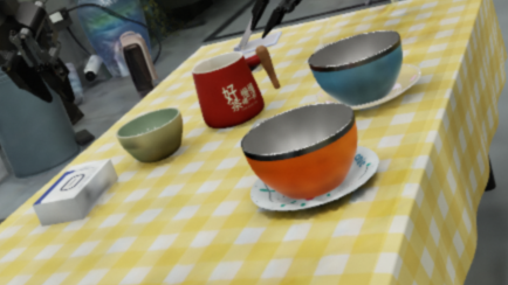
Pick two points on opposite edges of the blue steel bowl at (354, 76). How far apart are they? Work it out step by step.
Physical span ≈ 11.2 cm
Edge pixels: (316, 80), (402, 59)
Span in the image = sqrt((402 - 316)^2 + (80 - 59)^2) = 89 px
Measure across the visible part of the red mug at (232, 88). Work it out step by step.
Physical span ≈ 11.6 cm
Edge pixels: (198, 98), (276, 76)
Span in the image = sqrt((276 - 198)^2 + (98 - 76)^2) = 81 px
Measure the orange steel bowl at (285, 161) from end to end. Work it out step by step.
Physical span ≈ 11.1 cm
Edge pixels: (253, 169), (356, 135)
Span in the image = sqrt((356 - 253)^2 + (169 - 135)^2) = 108 px
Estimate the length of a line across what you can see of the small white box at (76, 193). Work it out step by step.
Physical span ≈ 12.6 cm
Edge pixels: (44, 226), (111, 159)
Span in the image = sqrt((111 - 44)^2 + (226 - 159)^2) = 95 px
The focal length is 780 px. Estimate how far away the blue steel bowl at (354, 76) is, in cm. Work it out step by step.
Depth = focal length * physical span / span in the image = 780 * 11.2 / 89 = 98.2 cm
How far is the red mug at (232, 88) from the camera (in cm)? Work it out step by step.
Depth = focal length * physical span / span in the image = 780 * 11.6 / 81 = 111.7 cm
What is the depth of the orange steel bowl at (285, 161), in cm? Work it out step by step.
Depth = focal length * physical span / span in the image = 780 * 11.1 / 108 = 80.2 cm
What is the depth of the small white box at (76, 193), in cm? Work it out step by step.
Depth = focal length * physical span / span in the image = 780 * 12.6 / 95 = 103.5 cm
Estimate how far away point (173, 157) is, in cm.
105.8
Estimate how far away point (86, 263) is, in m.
0.838
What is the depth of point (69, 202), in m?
0.950
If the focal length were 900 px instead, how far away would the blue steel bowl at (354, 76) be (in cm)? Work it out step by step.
Depth = focal length * physical span / span in the image = 900 * 11.2 / 89 = 113.3 cm
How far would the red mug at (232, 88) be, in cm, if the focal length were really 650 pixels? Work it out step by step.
Depth = focal length * physical span / span in the image = 650 * 11.6 / 81 = 93.1 cm
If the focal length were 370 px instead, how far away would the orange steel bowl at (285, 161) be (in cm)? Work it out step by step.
Depth = focal length * physical span / span in the image = 370 * 11.1 / 108 = 38.0 cm
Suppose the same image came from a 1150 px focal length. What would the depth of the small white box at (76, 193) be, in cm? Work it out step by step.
Depth = focal length * physical span / span in the image = 1150 * 12.6 / 95 = 152.5 cm
